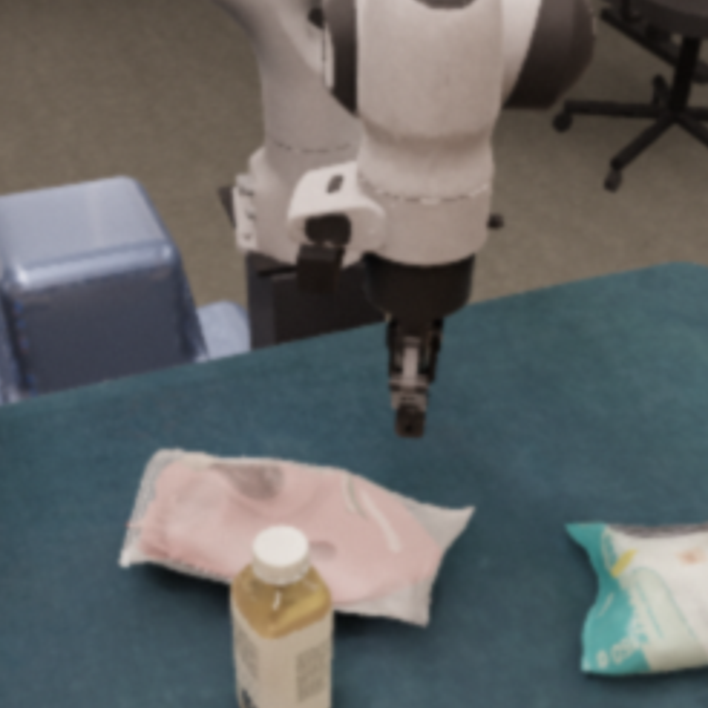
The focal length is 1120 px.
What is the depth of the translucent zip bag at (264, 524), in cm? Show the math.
Real span ≈ 24.1 cm
Endpoints: (138, 498), (440, 561)
Span in pixels = √((440 − 138)² + (561 − 498)²) = 309 px
Distance = focal length × real span / span in pixels = 1120 × 24.1 / 309 = 87.4 cm
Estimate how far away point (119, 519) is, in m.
0.983
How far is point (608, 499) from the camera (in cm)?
102.6
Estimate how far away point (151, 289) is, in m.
1.280
